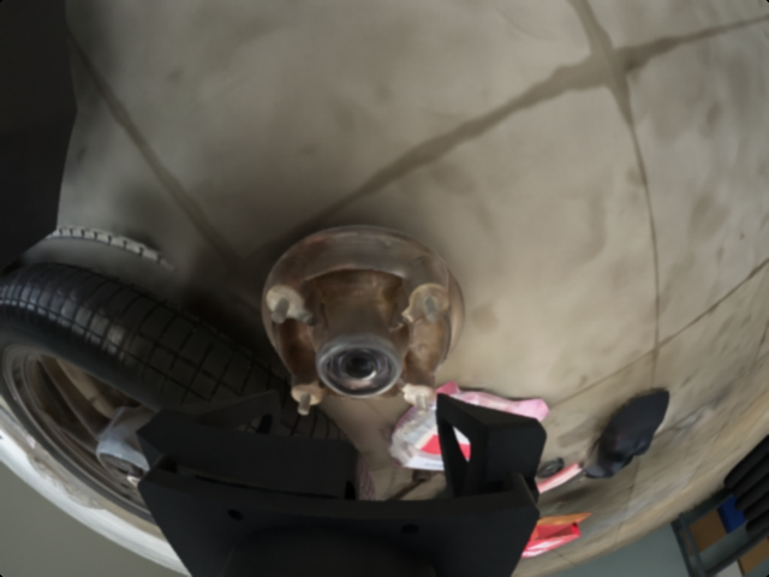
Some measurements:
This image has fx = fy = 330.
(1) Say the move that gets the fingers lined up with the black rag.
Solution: 31.7 cm to the right, then 14.0 cm down.
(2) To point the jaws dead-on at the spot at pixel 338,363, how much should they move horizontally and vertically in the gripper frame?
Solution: 1.1 cm to the left, then 1.5 cm up.
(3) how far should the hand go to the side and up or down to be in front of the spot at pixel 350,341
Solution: 0.3 cm to the left, then 3.2 cm up.
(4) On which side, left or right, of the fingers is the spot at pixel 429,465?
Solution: Right.
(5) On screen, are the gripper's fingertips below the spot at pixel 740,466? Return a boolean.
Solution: False.
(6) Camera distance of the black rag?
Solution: 30.6 cm.
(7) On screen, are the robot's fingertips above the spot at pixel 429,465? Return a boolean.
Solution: True.
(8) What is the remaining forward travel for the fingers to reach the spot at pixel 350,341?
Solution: 0.7 cm.
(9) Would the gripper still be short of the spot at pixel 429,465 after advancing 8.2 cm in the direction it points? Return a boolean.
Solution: True
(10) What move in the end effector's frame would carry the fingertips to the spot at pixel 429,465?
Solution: 6.4 cm to the right, then 16.3 cm down, then 13.1 cm forward.
